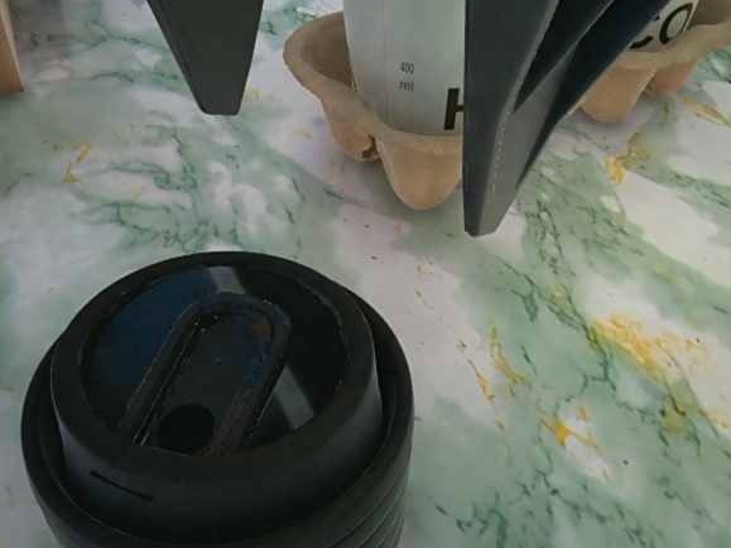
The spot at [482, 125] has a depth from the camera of 0.152 metres.
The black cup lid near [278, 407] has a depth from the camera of 0.185 metres.
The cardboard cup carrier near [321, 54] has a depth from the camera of 0.341 metres.
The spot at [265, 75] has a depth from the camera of 0.402 metres.
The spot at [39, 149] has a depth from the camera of 0.355 metres.
